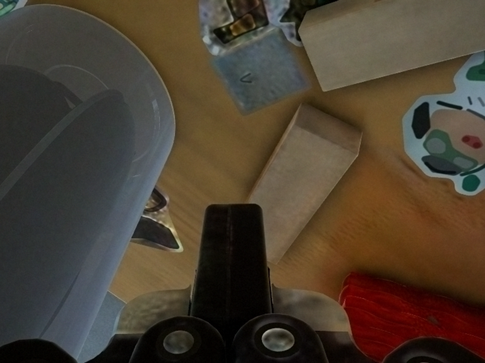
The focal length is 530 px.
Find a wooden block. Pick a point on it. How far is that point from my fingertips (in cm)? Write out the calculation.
Where the fingertips would meet: pixel (234, 241), depth ≈ 11.5 cm
Wooden block: pixel (285, 205), depth ≈ 21.0 cm
Ahead = object depth - fingertip depth = 21.0 - 11.5 = 9.5 cm
Right of the fingertips ≈ 1.9 cm
Down from the fingertips ≈ -0.4 cm
Distance = sqrt(ahead^2 + right^2 + down^2) = sqrt(9.5^2 + 1.9^2 + (-0.4)^2) = 9.7 cm
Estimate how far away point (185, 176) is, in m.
0.236
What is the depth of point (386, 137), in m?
0.193
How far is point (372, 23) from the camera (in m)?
0.152
